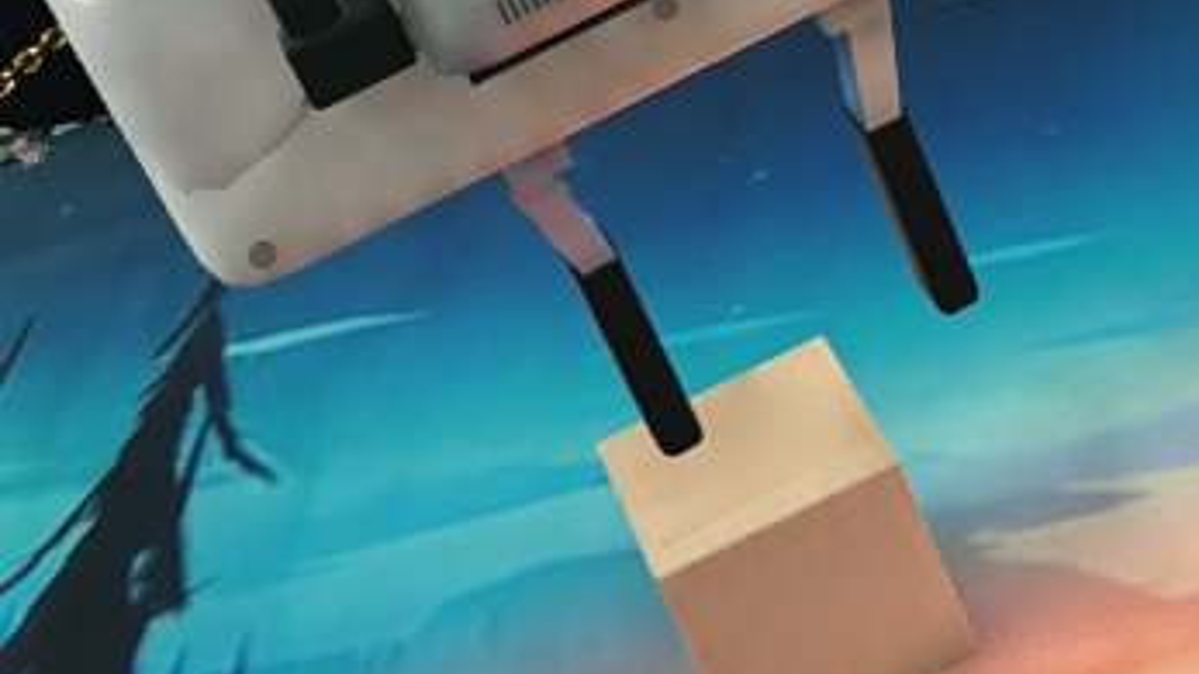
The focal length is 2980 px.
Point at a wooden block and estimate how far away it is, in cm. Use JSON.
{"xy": [768, 547], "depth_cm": 64.6}
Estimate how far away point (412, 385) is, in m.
0.851
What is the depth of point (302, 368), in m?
0.880
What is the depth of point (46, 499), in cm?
86.7
